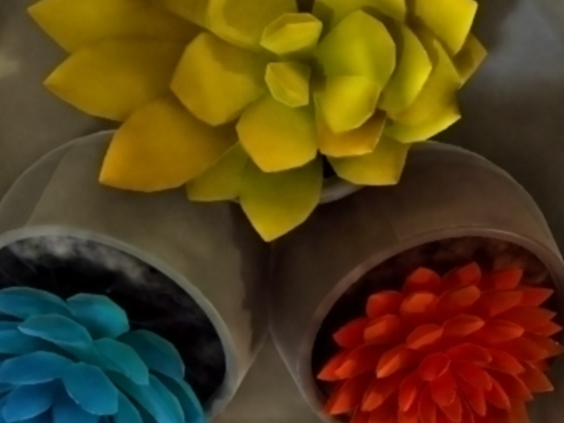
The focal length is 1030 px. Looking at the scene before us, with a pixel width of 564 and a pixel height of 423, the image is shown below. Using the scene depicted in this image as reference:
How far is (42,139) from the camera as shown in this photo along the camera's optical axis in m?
0.232

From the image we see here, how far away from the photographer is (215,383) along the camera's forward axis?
0.682 feet

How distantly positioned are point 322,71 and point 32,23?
7.6 centimetres

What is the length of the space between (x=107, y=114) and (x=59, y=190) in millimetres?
27

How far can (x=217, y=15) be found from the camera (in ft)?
0.520

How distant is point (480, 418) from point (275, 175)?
59mm

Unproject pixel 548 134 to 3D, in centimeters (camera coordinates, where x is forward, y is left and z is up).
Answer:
(21.9, -5.7, 1.7)

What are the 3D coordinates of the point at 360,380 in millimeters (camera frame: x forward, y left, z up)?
(193, -15, -32)

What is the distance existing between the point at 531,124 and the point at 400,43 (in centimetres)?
7.6

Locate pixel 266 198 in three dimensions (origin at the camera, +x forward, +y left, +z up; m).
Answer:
(0.179, 0.003, 0.002)

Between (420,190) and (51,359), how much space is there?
73mm

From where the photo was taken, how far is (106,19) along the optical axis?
171 mm

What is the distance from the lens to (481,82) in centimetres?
22.6

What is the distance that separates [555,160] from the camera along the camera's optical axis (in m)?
0.220

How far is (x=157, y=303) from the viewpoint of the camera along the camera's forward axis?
0.197m

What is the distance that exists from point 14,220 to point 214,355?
46 mm

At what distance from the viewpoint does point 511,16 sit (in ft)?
0.680

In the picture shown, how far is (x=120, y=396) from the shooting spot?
18.5cm
